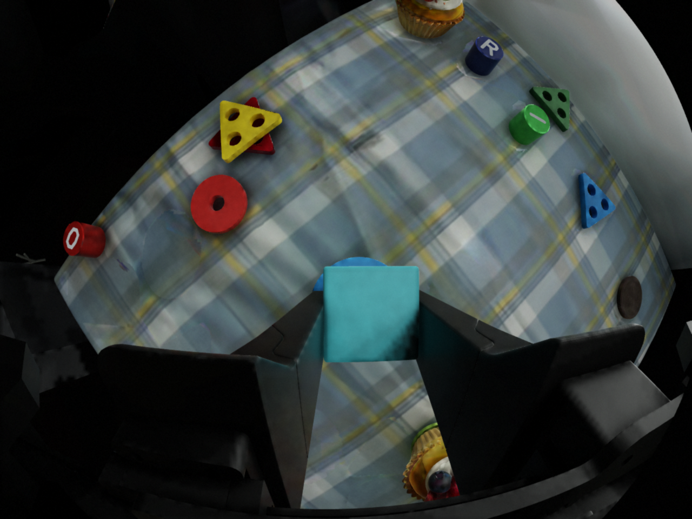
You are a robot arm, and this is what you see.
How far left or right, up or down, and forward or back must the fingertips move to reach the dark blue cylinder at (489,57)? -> right: 12.5 centimetres / up: 14.2 centimetres / forward: 15.5 centimetres
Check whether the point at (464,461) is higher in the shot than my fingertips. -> no
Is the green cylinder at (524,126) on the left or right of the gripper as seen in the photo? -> right
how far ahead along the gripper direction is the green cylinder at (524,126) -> about 13.4 centimetres
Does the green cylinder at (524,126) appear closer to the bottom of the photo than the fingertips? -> no
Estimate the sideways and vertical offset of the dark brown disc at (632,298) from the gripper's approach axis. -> right: 29.7 centimetres / down: 6.4 centimetres
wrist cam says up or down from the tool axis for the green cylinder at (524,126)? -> up
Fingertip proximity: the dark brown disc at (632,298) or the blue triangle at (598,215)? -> the blue triangle
